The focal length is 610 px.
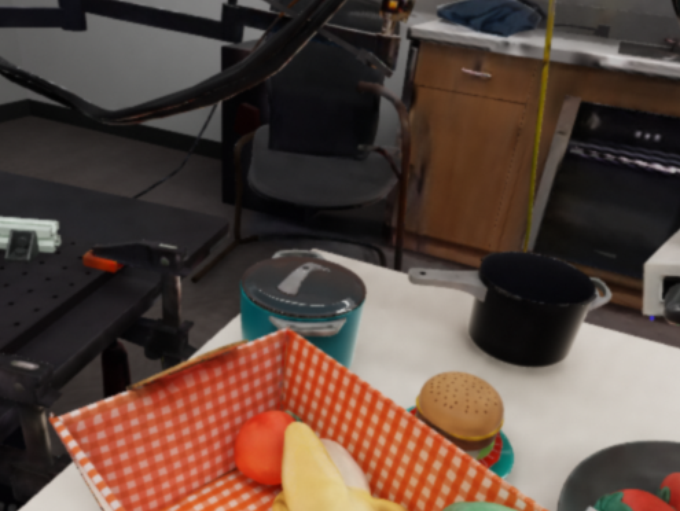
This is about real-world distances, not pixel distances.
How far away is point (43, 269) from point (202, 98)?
39.7 cm

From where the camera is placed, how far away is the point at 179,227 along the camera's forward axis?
74.1 centimetres

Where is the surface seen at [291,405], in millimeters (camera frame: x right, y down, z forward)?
(-36, 115, 448)

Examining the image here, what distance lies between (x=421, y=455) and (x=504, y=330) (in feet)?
0.85

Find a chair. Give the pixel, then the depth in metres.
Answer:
(327,110), 2.160 metres

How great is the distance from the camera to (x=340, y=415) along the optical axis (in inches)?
16.30

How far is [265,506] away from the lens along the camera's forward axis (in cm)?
40.9

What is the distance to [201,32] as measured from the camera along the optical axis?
89.6cm

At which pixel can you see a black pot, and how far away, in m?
(543, 311), 0.573 m

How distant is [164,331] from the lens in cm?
61.6

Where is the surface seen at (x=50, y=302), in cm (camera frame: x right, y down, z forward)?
(-25.8, 4.5, 53.5)

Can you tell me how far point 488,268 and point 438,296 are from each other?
89 mm

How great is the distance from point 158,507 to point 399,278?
44.1 centimetres

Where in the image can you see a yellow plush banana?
[335, 507]

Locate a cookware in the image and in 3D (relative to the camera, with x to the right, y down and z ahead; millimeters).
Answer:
(300, 294), at (-34, 37, 521)

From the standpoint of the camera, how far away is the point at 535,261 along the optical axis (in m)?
0.67

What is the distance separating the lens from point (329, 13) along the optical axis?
0.26 m

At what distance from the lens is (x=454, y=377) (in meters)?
0.47
